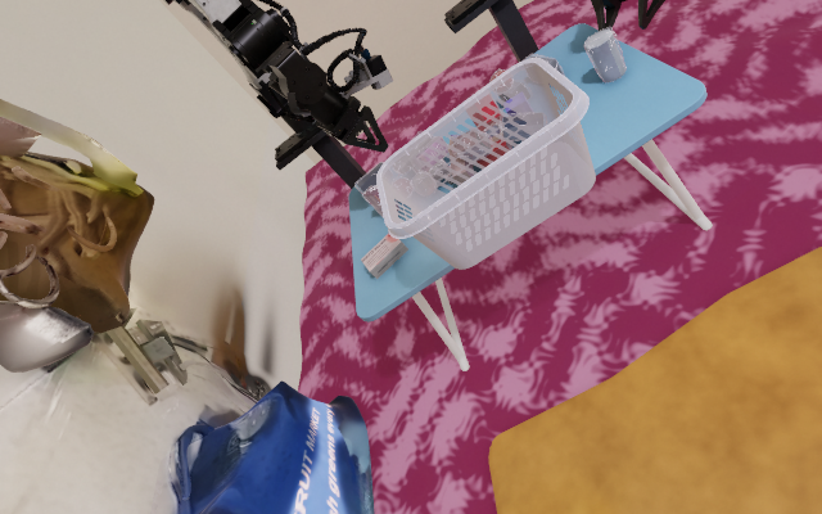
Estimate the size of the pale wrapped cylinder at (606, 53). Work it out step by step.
Actual size ≈ 7.6 cm
Edges: (596, 32), (619, 78)
Size in the image = √((619 − 596)² + (78 − 32)²) = 51 px
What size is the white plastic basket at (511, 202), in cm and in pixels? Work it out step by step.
Actual size ≈ 26.9 cm
Edges: (400, 238), (589, 99)
Size in the image = √((589 − 400)² + (238 − 99)²) = 235 px
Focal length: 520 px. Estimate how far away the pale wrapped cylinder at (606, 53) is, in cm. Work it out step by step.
Depth = focal length × actual size / size in the image = 520 × 7.6 / 51 = 77.5 cm
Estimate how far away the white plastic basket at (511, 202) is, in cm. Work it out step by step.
Depth = focal length × actual size / size in the image = 520 × 26.9 / 235 = 59.5 cm
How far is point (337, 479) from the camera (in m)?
0.858
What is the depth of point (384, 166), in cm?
77.2
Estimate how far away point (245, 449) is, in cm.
81.2
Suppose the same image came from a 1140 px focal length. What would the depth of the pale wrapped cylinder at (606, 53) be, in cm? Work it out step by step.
Depth = focal length × actual size / size in the image = 1140 × 7.6 / 51 = 169.9 cm
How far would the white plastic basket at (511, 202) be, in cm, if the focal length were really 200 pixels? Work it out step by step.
Depth = focal length × actual size / size in the image = 200 × 26.9 / 235 = 22.9 cm
